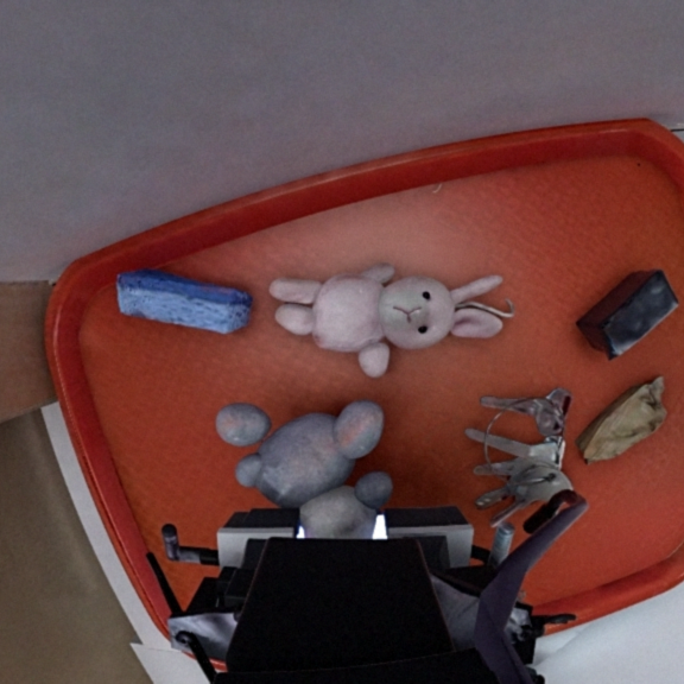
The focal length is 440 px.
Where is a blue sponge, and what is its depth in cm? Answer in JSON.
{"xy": [156, 293], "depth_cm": 20.4}
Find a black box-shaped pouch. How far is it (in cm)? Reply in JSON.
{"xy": [641, 298], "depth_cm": 17.2}
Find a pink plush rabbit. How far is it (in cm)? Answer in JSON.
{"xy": [367, 309], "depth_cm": 20.0}
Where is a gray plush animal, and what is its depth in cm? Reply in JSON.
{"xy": [325, 443], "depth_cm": 15.9}
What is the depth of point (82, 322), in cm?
24.1
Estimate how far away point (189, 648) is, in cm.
9.5
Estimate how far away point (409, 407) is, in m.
0.228
